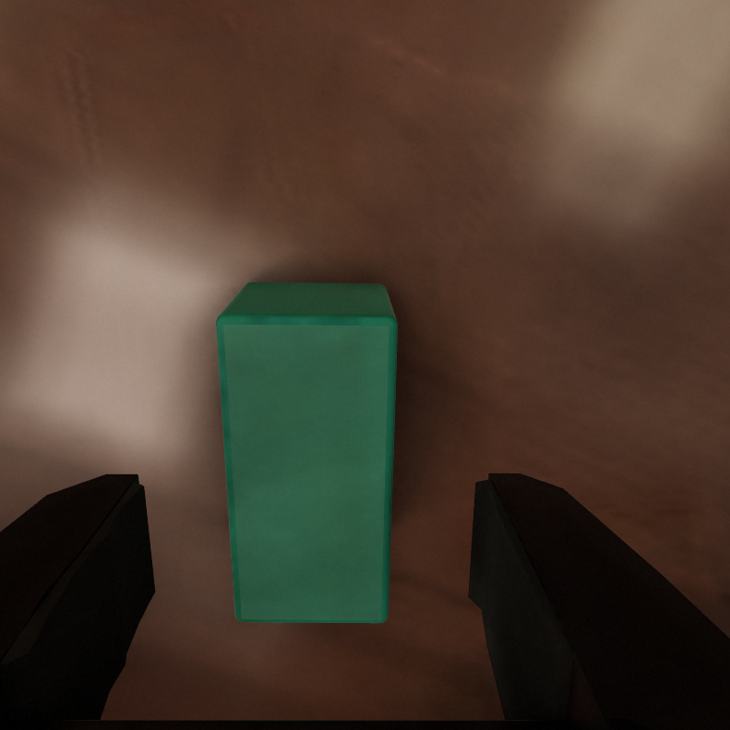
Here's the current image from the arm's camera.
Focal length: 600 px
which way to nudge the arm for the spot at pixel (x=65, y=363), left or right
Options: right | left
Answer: left
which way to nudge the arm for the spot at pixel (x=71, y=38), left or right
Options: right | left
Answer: left
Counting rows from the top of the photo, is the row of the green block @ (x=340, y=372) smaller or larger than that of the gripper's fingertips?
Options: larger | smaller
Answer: smaller
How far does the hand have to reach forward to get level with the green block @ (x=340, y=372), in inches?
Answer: 0.4 in.
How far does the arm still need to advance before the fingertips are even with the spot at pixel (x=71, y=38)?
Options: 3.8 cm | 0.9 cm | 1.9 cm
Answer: 3.8 cm
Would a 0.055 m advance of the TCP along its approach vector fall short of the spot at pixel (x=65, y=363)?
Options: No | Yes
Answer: No
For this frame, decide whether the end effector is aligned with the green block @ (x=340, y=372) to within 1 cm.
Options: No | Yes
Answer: No
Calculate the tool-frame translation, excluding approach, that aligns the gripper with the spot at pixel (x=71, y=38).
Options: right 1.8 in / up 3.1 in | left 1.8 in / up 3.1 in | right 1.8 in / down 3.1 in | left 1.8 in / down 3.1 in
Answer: left 1.8 in / up 3.1 in
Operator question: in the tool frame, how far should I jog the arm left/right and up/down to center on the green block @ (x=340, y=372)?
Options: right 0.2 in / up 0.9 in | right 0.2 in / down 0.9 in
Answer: right 0.2 in / up 0.9 in
